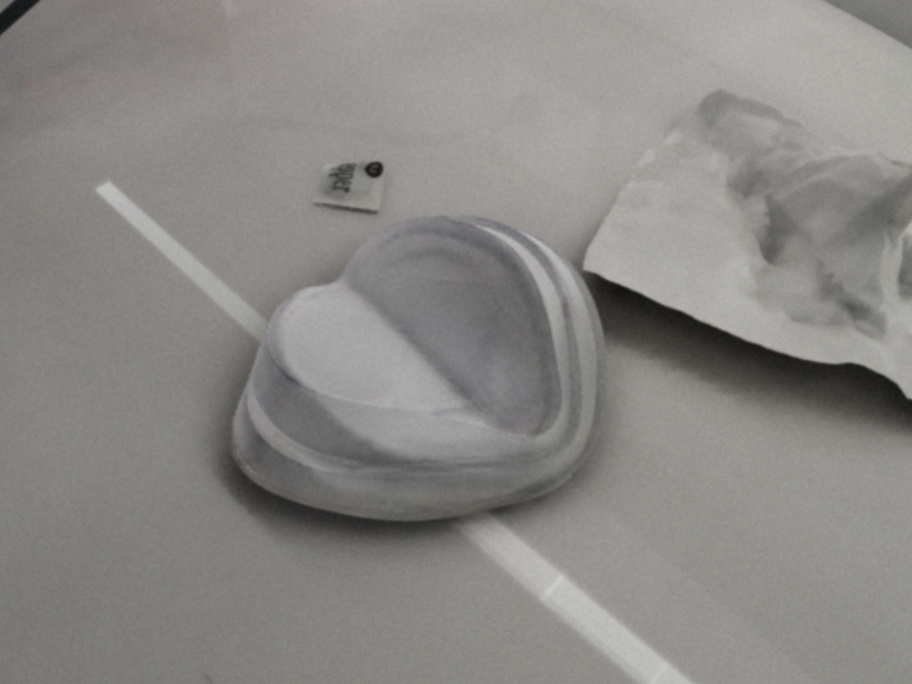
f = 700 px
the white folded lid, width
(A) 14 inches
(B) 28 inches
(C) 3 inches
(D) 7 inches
C
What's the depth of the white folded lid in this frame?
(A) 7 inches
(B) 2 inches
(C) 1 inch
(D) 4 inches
A
